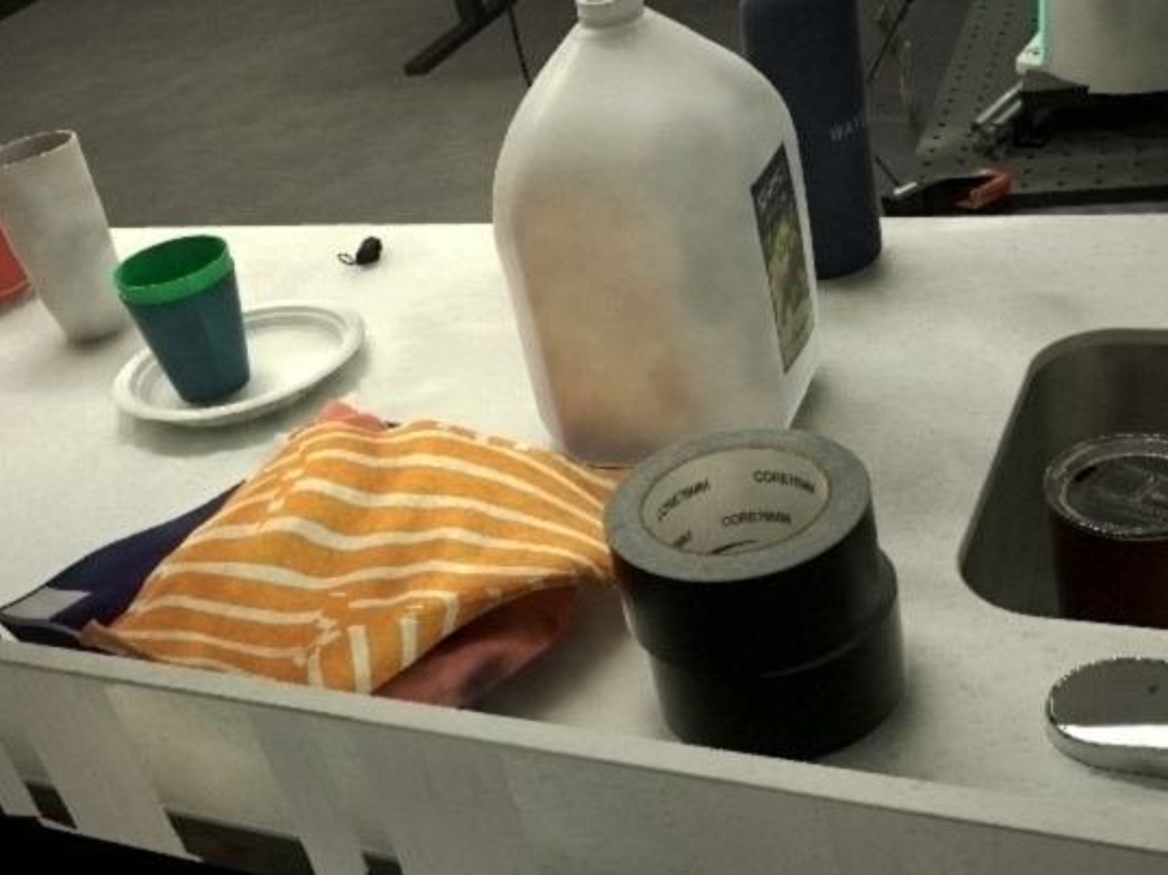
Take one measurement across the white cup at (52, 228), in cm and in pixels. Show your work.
Physical span ≈ 15.7 cm
Opposite edges: (19, 140), (94, 338)
Apparent span = √((94 - 19)² + (338 - 140)²) = 212 px
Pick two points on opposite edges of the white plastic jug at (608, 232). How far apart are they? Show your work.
Physical span ≈ 16.8 cm
Opposite edges: (497, 248), (807, 204)
Apparent span = √((807 - 497)² + (248 - 204)²) = 313 px
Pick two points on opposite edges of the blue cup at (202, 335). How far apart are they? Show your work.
Physical span ≈ 6.3 cm
Opposite edges: (152, 352), (242, 322)
Apparent span = √((242 - 152)² + (352 - 322)²) = 95 px
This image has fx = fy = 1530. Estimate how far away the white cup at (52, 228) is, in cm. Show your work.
Distance = focal length · physical span / apparent span = 1530 · 15.7 / 212 = 113.3 cm
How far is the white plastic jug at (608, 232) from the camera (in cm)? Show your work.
Distance = focal length · physical span / apparent span = 1530 · 16.8 / 313 = 82.1 cm
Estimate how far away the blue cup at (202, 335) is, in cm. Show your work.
Distance = focal length · physical span / apparent span = 1530 · 6.3 / 95 = 101.5 cm
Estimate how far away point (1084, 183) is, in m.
1.10
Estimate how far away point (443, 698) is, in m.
0.68
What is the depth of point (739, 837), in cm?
52.3
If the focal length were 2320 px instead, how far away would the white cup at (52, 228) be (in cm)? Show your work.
Distance = focal length · physical span / apparent span = 2320 · 15.7 / 212 = 171.8 cm
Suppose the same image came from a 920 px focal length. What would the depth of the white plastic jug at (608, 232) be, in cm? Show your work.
Distance = focal length · physical span / apparent span = 920 · 16.8 / 313 = 49.4 cm
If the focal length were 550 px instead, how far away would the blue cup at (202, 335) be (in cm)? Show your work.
Distance = focal length · physical span / apparent span = 550 · 6.3 / 95 = 36.5 cm
